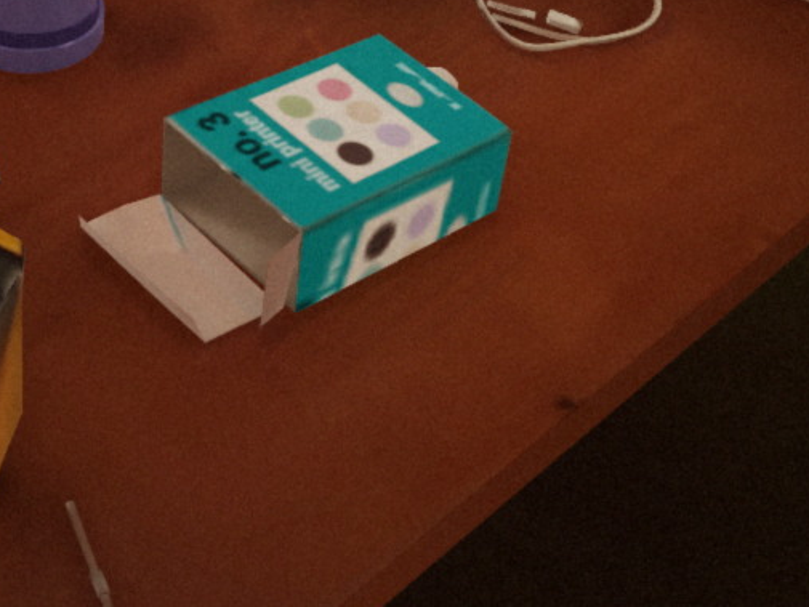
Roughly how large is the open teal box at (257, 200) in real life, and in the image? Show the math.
Physical size ≈ 17.6 cm
Opposite edges: (126, 268), (465, 94)
Size in pixels = √((465 − 126)² + (268 − 94)²) = 381 px
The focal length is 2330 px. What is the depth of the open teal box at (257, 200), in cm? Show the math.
Distance from the camera = focal length × physical size / size in pixels = 2330 × 17.6 / 381 = 107.6 cm
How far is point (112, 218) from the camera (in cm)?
104.9
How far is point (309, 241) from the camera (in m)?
0.994
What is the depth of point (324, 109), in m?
1.056
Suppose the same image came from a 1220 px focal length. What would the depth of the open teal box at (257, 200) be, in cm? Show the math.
Distance from the camera = focal length × physical size / size in pixels = 1220 × 17.6 / 381 = 56.4 cm
